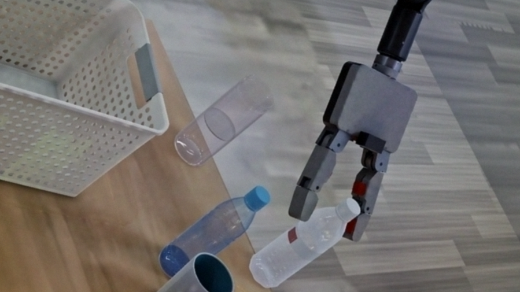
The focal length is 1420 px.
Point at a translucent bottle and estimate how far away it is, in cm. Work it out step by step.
Pixel: (328, 224)
Edge pixels: (286, 231), (309, 263)
Size in the image = sqrt((309 - 286)^2 + (263 - 231)^2) = 39 px
Actual size ≈ 6.5 cm
Distance from the camera = focal length * actual size / size in the image = 1420 * 6.5 / 39 = 236.7 cm
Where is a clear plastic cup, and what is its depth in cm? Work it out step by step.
Pixel: (248, 104)
Edge pixels: (180, 157), (267, 84)
Size in the image = sqrt((267 - 180)^2 + (157 - 84)^2) = 114 px
Actual size ≈ 19.4 cm
Distance from the camera = focal length * actual size / size in the image = 1420 * 19.4 / 114 = 241.6 cm
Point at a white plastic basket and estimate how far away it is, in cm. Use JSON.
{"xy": [24, 126], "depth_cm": 197.8}
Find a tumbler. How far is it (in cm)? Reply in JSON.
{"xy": [186, 287], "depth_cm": 210.4}
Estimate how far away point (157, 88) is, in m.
2.114
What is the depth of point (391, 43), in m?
2.314
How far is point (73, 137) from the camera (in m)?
2.029
